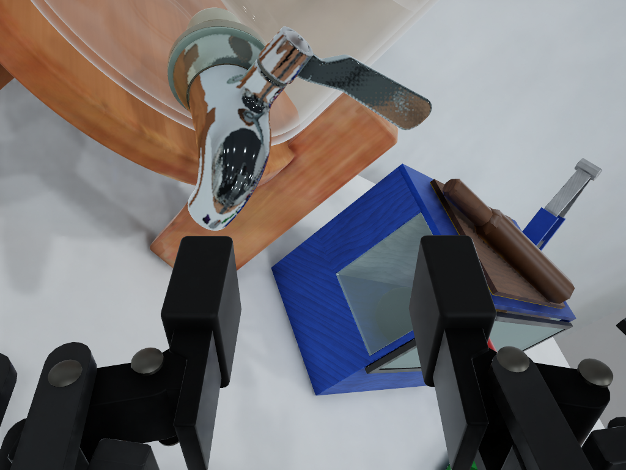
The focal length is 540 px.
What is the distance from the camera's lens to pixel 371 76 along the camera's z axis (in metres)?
0.154

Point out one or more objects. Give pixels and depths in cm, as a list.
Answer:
- pestle [511, 253]: 32.7 cm

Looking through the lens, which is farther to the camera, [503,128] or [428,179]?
[503,128]

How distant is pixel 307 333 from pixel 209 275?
26.0cm

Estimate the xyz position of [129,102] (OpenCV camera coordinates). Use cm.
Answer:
(-6.1, -4.4, 18.2)

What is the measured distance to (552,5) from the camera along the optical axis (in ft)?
1.550

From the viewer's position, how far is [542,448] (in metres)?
0.062

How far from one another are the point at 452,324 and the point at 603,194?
832 millimetres

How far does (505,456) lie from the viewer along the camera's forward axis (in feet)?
0.251

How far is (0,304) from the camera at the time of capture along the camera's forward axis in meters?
0.220

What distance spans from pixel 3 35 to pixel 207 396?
14.3 cm

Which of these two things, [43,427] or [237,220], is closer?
[43,427]

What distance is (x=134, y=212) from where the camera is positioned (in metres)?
0.305

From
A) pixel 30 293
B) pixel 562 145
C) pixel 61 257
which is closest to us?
pixel 30 293

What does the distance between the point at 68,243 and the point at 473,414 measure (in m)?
0.237

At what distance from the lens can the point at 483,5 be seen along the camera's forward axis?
45.1 centimetres

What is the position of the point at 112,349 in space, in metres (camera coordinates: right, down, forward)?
(-0.090, 0.051, 0.245)

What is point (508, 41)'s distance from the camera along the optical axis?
1.617ft
